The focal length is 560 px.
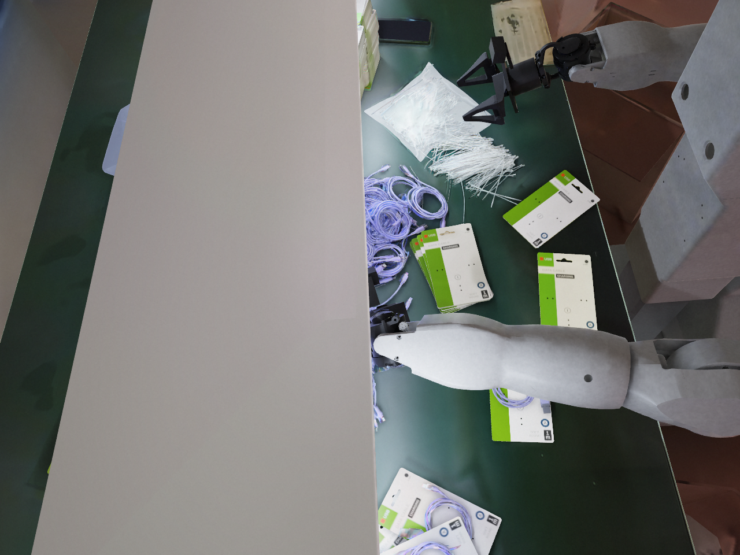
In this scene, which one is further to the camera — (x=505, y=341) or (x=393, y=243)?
(x=393, y=243)

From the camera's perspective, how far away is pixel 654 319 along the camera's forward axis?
4.537 feet

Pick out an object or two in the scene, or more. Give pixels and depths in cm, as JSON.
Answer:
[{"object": "card", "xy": [533, 216], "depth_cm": 115.4}]

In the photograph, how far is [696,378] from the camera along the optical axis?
2.232ft

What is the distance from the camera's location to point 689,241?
101.6 centimetres

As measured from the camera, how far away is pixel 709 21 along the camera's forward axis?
2.603ft

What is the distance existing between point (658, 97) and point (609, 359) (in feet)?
5.118

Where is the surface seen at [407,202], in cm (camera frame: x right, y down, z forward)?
(7.9, -15.8, 117.4)

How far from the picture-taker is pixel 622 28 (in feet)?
3.350

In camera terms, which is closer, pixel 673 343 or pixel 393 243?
pixel 673 343

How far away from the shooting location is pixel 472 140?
125.1cm

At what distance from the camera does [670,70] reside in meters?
1.027

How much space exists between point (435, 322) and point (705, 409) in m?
0.343

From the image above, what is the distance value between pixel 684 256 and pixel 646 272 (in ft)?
0.547

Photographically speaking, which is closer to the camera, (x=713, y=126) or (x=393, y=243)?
(x=713, y=126)

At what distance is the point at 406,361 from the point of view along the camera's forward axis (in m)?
0.764

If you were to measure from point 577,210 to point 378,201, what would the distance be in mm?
409

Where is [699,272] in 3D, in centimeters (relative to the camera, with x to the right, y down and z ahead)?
(64.6, -1.0, 109.8)
